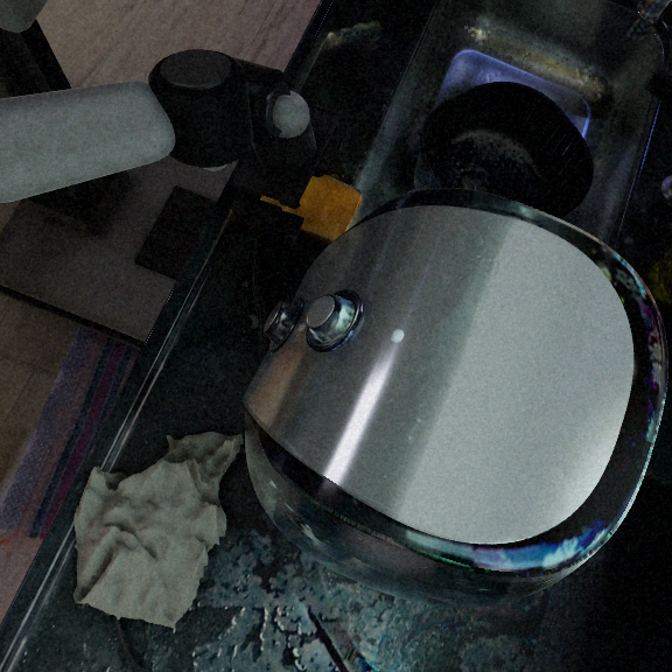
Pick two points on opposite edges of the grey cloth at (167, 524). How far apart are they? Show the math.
Actual size ≈ 13.3 cm
Edges: (77, 506), (224, 536)
Size in pixels = sqrt((224 - 77)^2 + (536 - 506)^2) = 150 px
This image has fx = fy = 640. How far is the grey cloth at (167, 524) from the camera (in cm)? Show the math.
Distance from the camera = focal length * actual size / size in pixels = 640 * 13.3 / 150 = 56.7 cm
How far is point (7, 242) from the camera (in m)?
1.318
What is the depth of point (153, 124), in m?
0.416
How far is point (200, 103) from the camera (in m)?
0.411
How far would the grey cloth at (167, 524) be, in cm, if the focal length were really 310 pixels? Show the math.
Distance from the camera = focal length * actual size / size in pixels = 310 * 13.3 / 150 = 27.5 cm
